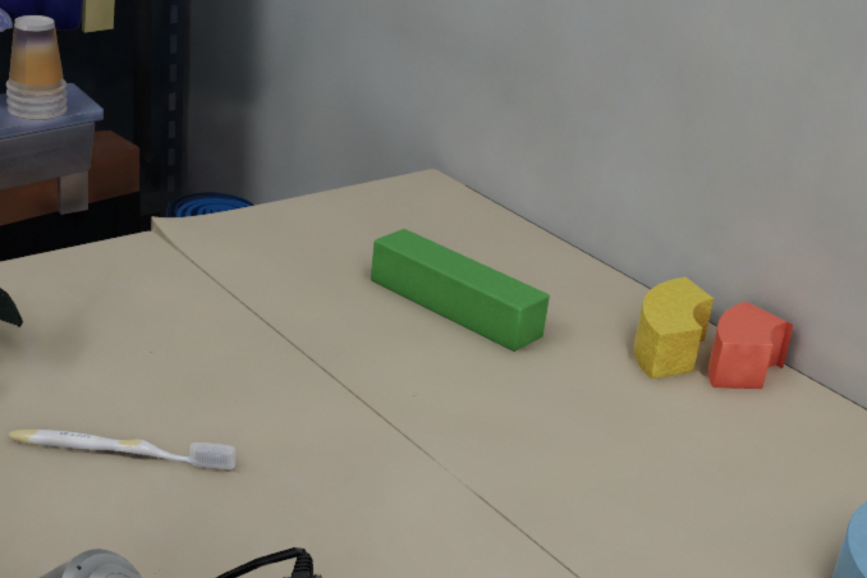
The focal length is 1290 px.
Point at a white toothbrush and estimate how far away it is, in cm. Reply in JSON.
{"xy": [64, 439], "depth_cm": 105.3}
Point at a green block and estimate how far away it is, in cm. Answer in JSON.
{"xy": [414, 265], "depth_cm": 132.0}
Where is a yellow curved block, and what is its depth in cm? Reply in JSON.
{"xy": [664, 325], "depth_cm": 122.8}
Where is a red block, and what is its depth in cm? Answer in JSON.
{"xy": [748, 349], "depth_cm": 121.2}
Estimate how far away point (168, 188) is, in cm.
223.9
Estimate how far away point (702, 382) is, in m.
1.235
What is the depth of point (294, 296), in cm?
132.9
